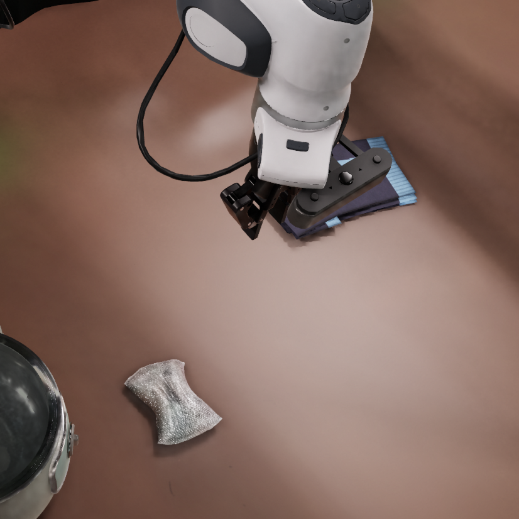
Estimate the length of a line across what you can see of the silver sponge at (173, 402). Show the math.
Actual span ≈ 11.9 cm
Endpoints: (151, 363), (193, 437)
Span in pixels = √((193 - 151)² + (437 - 363)²) = 85 px
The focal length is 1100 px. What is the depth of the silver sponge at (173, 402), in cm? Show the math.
Depth = focal length × actual span / span in pixels = 1100 × 11.9 / 85 = 154.0 cm
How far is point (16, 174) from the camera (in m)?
1.679
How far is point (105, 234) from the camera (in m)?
1.639
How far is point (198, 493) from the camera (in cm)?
141.7
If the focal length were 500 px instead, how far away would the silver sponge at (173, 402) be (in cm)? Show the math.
Depth = focal length × actual span / span in pixels = 500 × 11.9 / 85 = 70.0 cm
